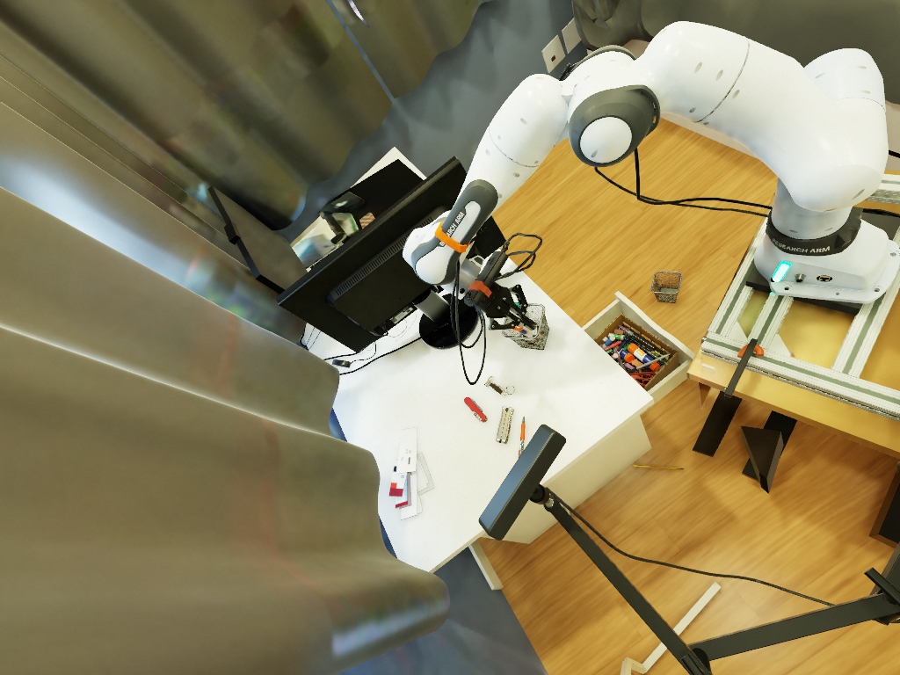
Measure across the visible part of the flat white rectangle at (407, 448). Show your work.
Physical size ≈ 12.7 cm
Edges: (406, 472), (408, 428)
Size in pixels = √((408 − 406)² + (472 − 428)²) = 44 px
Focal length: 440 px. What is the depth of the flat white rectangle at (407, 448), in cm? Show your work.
Depth = focal length × physical size ÷ size in pixels = 440 × 12.7 ÷ 44 = 127.0 cm
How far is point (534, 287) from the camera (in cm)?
129.0
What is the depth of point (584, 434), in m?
1.05
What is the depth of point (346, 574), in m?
0.76
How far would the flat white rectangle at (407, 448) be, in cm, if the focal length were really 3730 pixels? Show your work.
Depth = focal length × physical size ÷ size in pixels = 3730 × 12.7 ÷ 44 = 1076.6 cm
